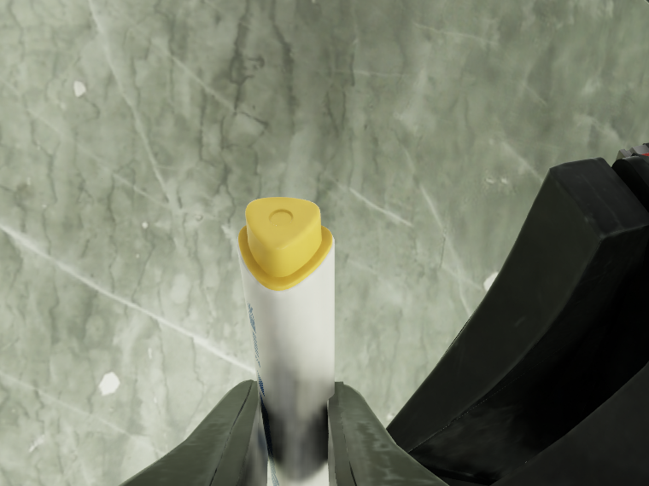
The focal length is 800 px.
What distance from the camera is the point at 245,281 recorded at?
111 millimetres

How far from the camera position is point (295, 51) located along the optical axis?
27.7 centimetres

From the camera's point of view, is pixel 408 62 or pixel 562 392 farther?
pixel 408 62

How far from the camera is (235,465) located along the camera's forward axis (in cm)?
9.7

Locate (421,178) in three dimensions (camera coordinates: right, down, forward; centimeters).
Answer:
(3.7, -2.5, 30.9)

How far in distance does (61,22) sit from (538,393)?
0.175 metres

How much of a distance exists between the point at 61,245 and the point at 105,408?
59 millimetres

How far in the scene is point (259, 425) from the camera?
5.45 inches

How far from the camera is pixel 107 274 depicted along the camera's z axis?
0.262 meters

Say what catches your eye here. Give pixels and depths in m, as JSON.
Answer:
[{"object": "white pen", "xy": [290, 312], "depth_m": 0.108}]

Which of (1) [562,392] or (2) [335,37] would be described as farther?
(2) [335,37]

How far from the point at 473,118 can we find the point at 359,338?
9.7 centimetres

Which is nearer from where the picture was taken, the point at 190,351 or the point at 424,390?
the point at 424,390

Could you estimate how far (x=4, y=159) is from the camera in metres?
0.241

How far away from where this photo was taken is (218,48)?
26.5 cm

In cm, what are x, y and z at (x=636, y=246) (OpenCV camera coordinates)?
(5.8, 0.1, 14.9)

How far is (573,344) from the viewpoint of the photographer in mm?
166

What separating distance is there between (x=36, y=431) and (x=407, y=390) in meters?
0.144
